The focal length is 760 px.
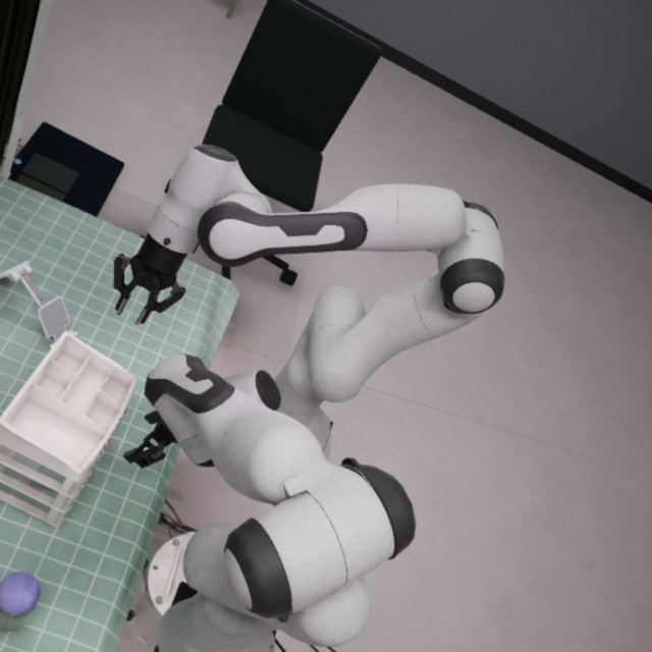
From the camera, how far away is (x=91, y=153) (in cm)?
297.5

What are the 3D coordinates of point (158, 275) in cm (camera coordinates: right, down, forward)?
(-29.1, -8.7, 131.1)

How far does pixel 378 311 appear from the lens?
138.3cm

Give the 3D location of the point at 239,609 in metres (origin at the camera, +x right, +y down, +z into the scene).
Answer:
(-0.118, 0.389, 1.036)

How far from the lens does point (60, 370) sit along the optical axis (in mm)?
1297

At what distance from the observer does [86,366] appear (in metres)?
1.364

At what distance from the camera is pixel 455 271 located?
1.212 metres

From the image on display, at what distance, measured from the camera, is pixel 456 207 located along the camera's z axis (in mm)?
1197

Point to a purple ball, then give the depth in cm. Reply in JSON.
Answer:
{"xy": [15, 590], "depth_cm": 116.5}

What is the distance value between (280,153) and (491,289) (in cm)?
170.0

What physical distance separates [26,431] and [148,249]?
36.0 cm

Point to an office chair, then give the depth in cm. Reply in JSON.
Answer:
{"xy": [287, 74], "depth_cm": 265.2}

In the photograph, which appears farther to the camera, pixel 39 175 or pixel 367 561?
pixel 39 175

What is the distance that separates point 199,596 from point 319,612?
0.445 metres

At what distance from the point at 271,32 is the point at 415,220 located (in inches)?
63.69

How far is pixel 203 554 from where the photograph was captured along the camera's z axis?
1.056 meters

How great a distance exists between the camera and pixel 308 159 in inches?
110.53

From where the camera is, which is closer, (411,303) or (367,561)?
(367,561)

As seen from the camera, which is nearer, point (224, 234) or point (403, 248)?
point (224, 234)

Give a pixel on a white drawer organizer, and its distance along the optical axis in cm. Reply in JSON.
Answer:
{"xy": [88, 385], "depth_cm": 134.3}
